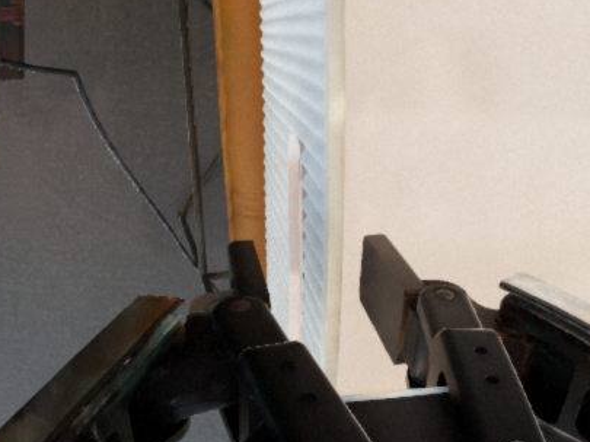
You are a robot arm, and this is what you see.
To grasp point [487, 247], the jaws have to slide right.
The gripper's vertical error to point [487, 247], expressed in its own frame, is 50 millimeters down.
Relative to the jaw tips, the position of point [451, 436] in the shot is lower.
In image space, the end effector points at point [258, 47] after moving up.
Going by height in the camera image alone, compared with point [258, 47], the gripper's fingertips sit lower.
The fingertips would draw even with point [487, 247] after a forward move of 128 millimeters.
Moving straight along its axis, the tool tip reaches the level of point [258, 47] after 144 millimeters.
